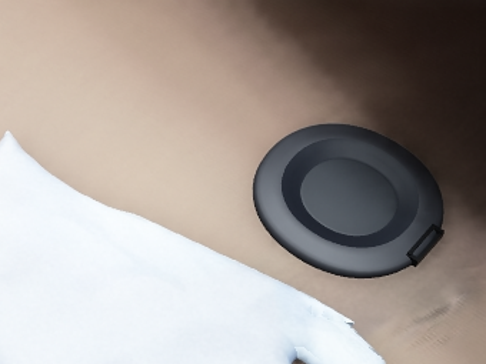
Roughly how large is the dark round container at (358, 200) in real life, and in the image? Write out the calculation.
Physical size ≈ 6.9 cm
Edges: (263, 158), (435, 244)
Size in pixels = √((435 − 263)² + (244 − 158)²) = 192 px
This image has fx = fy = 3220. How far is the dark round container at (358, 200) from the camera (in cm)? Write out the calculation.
Distance = focal length × physical size ÷ size in pixels = 3220 × 6.9 ÷ 192 = 115.7 cm
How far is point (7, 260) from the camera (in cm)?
110.1
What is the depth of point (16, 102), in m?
1.15
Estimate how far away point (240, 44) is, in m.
1.18
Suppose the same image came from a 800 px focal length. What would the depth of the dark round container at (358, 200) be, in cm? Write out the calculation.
Distance = focal length × physical size ÷ size in pixels = 800 × 6.9 ÷ 192 = 28.8 cm
